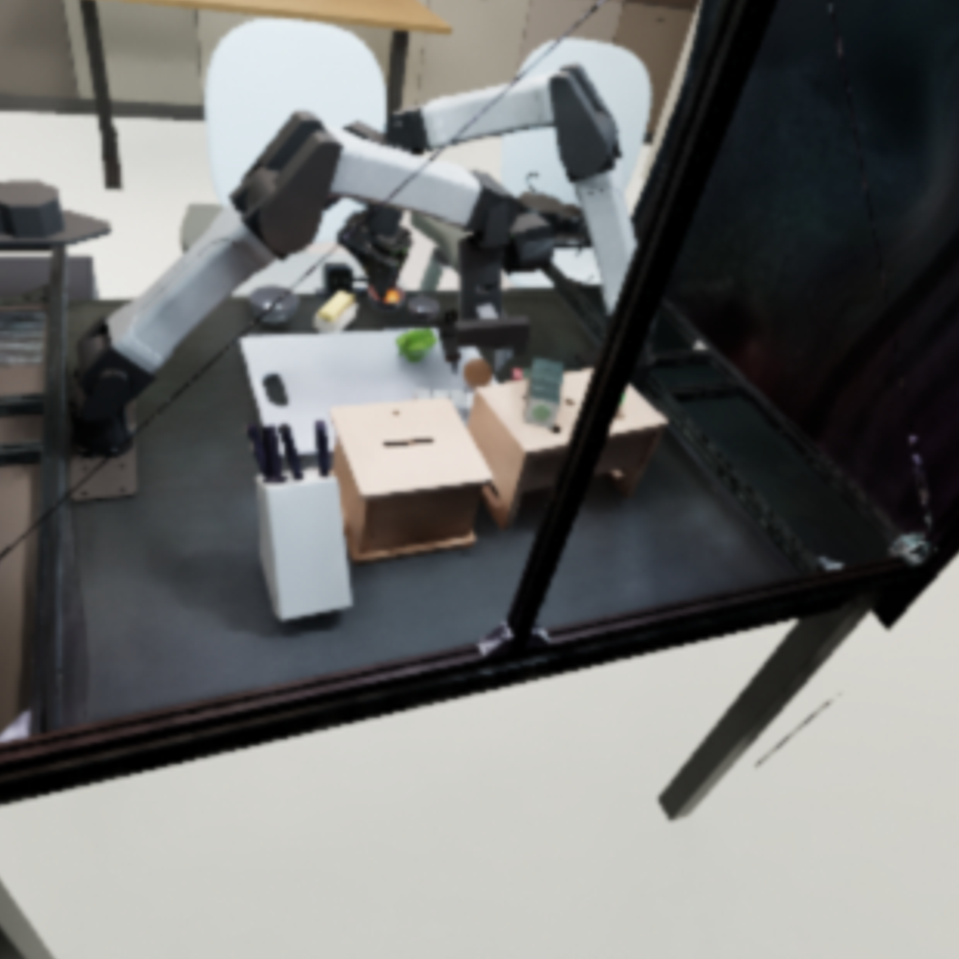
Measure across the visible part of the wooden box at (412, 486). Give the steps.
Physical size ≈ 17.7 cm
Edges: (399, 402), (424, 553)
Apparent size = √((424 - 399)² + (553 - 402)²) = 153 px
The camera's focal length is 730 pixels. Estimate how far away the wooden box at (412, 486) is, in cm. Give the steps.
Distance = focal length × physical size / apparent size = 730 × 17.7 / 153 = 84.5 cm
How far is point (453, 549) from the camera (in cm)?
85.1
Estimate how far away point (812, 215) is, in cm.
113.3
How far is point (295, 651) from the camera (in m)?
0.723
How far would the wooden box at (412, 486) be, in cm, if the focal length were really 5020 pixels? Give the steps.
Distance = focal length × physical size / apparent size = 5020 × 17.7 / 153 = 580.7 cm
